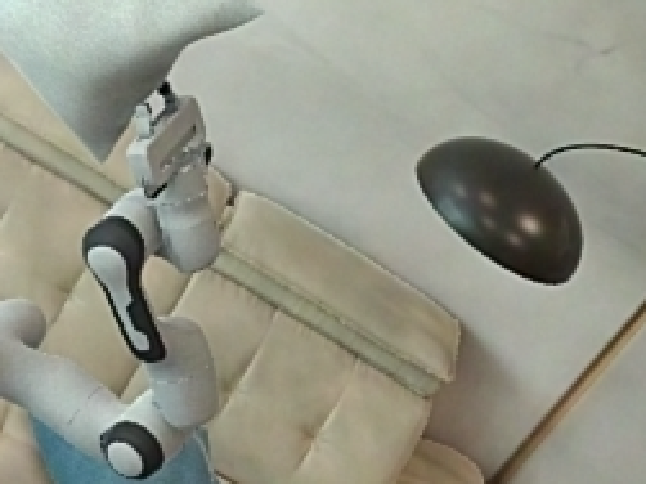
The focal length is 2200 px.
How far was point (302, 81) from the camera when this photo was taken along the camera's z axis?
15.145 feet

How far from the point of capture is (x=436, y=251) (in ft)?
15.694

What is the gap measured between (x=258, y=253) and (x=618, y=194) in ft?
2.565

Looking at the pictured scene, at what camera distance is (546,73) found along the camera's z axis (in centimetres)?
457.1

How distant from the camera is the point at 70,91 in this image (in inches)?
129.23

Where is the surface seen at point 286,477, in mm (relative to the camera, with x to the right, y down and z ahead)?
(-75, 492, 4611)

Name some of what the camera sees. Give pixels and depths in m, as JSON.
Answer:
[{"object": "black floor lamp", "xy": [487, 217], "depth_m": 4.198}]

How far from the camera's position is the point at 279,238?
4.633m

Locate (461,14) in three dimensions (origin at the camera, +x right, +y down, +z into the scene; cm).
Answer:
(28.7, -47.0, 452.2)

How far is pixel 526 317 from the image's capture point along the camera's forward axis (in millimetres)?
4846

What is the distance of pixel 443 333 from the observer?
4.734 m

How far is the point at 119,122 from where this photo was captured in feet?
11.020
